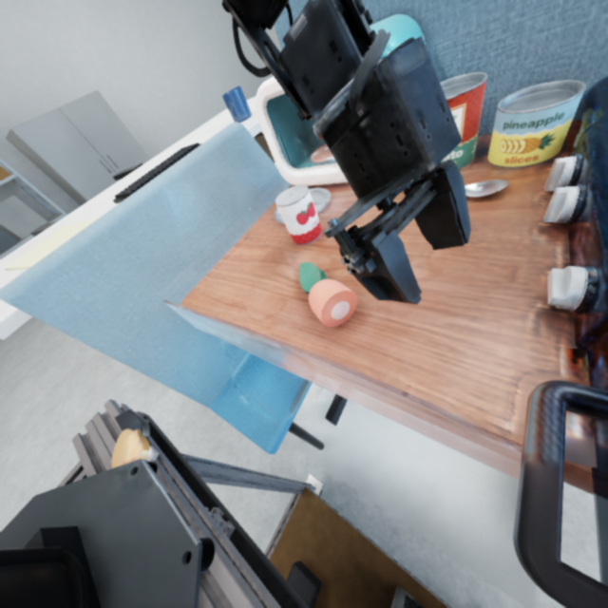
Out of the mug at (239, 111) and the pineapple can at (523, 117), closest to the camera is the pineapple can.
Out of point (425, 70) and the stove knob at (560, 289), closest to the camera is point (425, 70).
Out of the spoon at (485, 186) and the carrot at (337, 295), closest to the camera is the carrot.
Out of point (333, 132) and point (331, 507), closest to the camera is point (333, 132).
